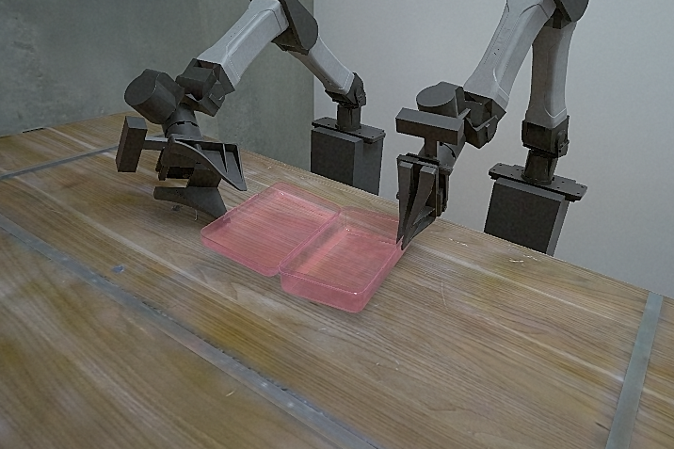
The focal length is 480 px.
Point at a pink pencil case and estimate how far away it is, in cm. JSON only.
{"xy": [346, 248], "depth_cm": 73.9}
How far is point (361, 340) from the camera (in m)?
0.562
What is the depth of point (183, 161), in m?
0.726
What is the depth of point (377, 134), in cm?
123.0
